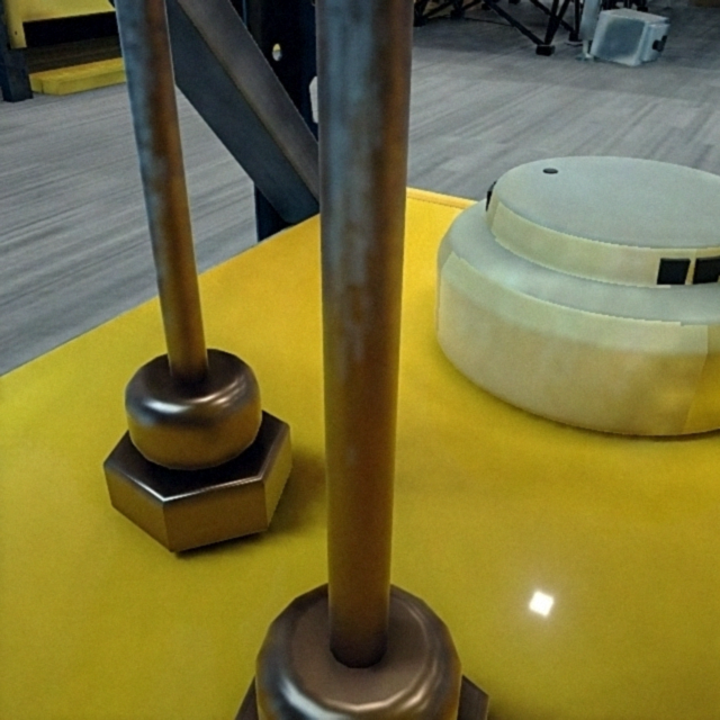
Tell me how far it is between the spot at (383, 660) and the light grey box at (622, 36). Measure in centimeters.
213.5
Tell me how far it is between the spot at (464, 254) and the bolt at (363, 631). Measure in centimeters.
12.3
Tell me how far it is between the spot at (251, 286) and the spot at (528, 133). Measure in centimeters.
118.7
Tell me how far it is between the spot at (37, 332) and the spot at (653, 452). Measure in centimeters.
61.6
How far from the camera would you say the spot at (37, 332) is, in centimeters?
66.9
